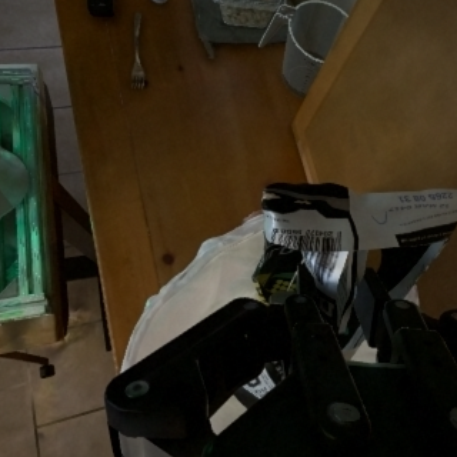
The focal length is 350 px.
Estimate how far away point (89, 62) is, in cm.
64.0
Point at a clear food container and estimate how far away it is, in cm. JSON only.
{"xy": [252, 14], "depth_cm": 69.0}
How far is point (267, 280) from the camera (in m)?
0.23
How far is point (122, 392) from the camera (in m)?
0.08
